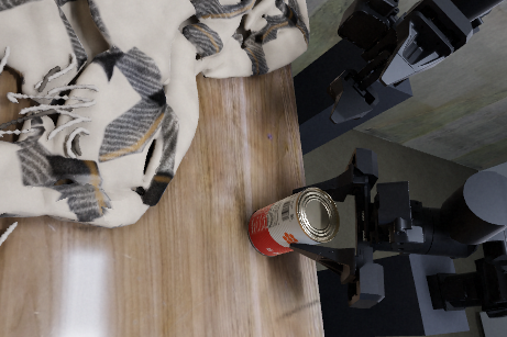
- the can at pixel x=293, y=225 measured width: 5.6cm
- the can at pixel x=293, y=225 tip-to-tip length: 11.8cm
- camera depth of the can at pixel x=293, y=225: 47.0cm
